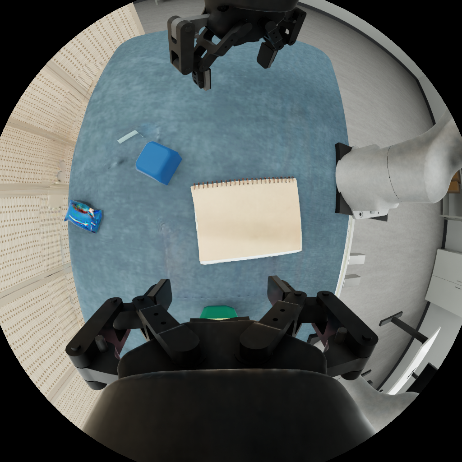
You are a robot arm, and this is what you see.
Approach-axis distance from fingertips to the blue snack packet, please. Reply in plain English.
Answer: The blue snack packet lies ahead of the gripper tips, along the gripper axis, by 16.1 centimetres.
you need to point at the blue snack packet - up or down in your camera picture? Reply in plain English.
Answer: To face the blue snack packet head-on, the arm should shift in its camera frame up.
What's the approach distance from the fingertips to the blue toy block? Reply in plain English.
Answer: The fingertips would draw level with the blue toy block after a forward move of 12.7 centimetres.
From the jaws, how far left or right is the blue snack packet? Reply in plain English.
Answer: In the left-right direction, the blue snack packet is displaced from the claw by 29.2 centimetres left.
